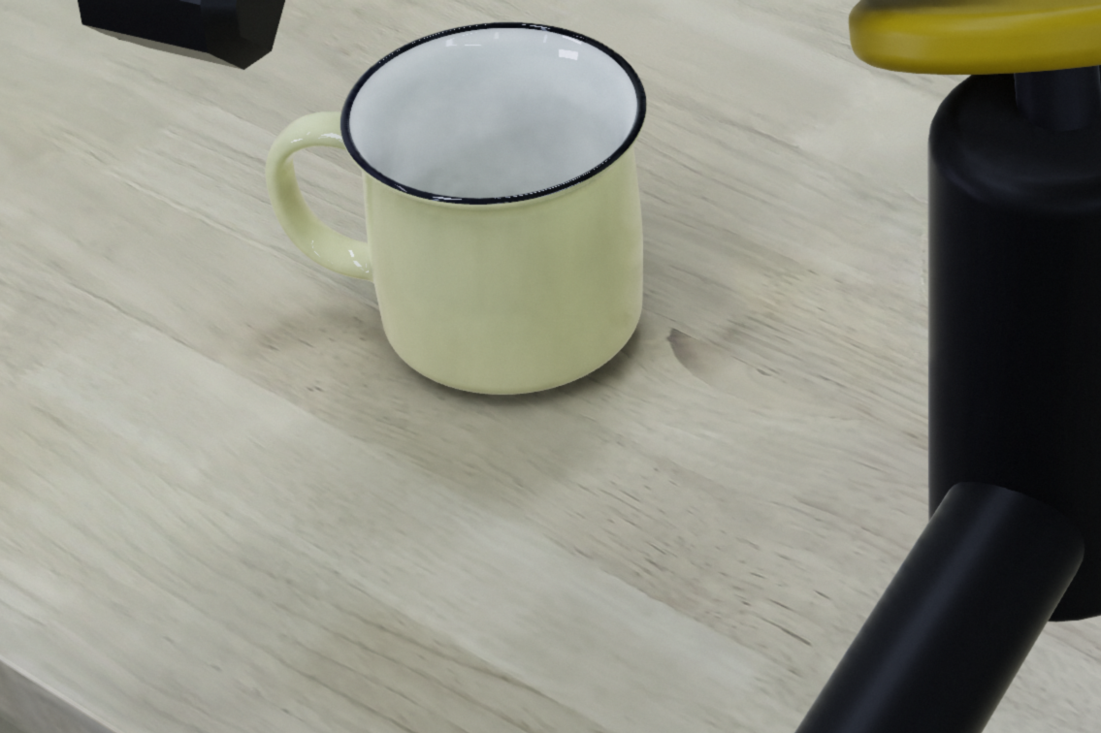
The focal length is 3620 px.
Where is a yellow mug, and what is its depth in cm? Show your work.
Location: (557, 283)
Edges: (270, 203), (641, 211)
Apparent span = sqrt((641 - 270)^2 + (211 - 203)^2) = 371 px
Actual span: about 12.4 cm
Distance from the camera = focal length * actual span / apparent span = 3620 * 12.4 / 371 = 121.0 cm
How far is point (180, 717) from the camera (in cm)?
105.9
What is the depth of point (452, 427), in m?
1.15
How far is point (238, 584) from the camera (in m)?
1.10
